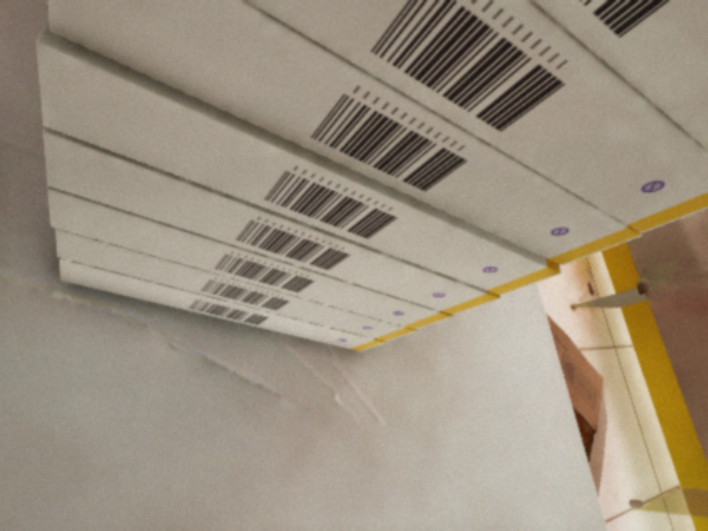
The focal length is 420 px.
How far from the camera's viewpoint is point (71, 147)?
85 millimetres

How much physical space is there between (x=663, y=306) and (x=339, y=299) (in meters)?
1.36

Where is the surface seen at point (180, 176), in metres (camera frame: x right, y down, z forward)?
(-0.038, -0.020, 0.093)

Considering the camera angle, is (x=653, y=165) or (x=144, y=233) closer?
(x=653, y=165)

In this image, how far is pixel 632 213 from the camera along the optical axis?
98 millimetres

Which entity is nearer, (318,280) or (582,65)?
(582,65)

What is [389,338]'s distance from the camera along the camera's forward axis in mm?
184

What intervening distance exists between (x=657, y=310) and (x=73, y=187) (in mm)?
1446

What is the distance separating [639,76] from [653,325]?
1.74 metres

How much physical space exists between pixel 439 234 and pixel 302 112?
0.154 feet

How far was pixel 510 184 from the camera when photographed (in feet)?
0.30

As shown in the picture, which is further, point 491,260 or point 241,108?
point 491,260

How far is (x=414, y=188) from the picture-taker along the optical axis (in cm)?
9.5

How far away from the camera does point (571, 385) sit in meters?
0.80

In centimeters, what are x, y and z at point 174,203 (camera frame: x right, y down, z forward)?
(-4.3, -1.5, 10.1)

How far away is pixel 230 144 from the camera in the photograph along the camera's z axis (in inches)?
3.24

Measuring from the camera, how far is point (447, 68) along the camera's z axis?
6.7cm

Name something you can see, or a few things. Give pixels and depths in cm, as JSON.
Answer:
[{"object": "white medicine box", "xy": [194, 215], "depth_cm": 10.5}]
